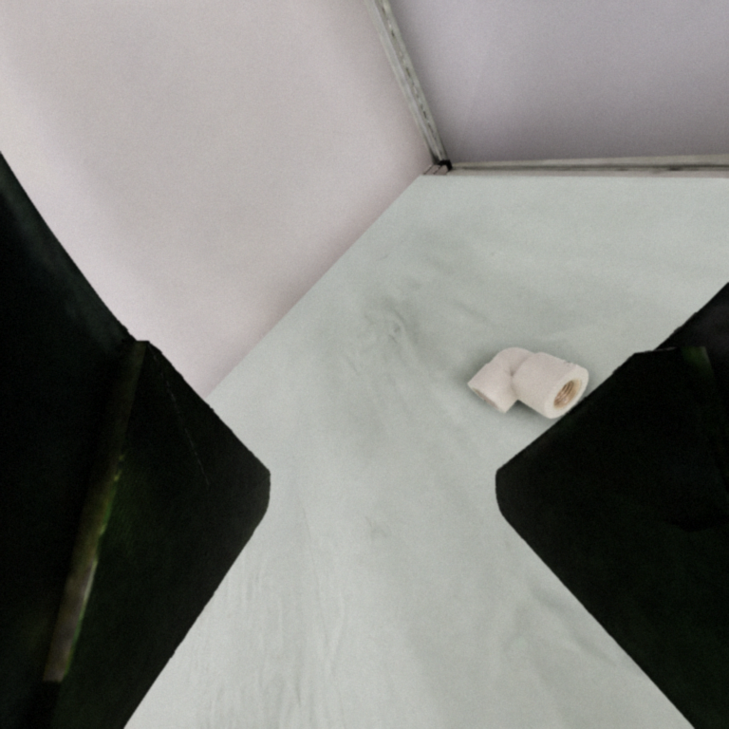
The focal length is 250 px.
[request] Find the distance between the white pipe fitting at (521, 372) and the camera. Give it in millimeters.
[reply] 164 millimetres
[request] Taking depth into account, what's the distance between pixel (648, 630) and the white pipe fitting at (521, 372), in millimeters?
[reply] 141 millimetres
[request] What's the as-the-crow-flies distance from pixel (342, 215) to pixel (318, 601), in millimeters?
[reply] 595 millimetres
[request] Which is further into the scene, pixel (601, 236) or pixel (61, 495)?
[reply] pixel (601, 236)
